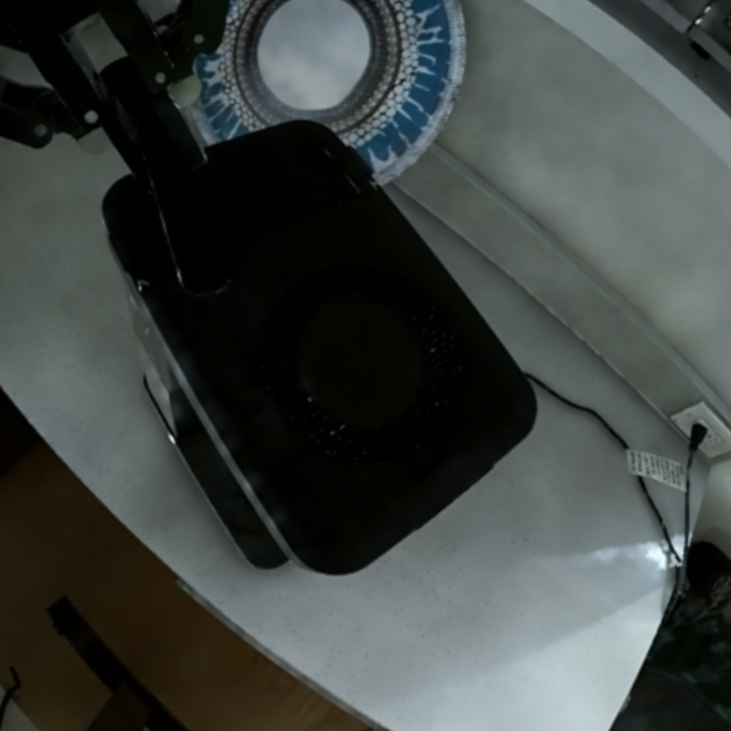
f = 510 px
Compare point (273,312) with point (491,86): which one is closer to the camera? Point (273,312)
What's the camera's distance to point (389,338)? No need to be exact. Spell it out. Twenty-eight centimetres
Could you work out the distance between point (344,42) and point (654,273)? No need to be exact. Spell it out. Fifty-three centimetres
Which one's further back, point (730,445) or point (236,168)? Point (730,445)
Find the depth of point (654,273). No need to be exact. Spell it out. Sixty-five centimetres
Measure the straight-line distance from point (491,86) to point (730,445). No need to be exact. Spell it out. Sixty-nine centimetres
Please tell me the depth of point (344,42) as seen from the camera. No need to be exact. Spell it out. Fifty-eight centimetres
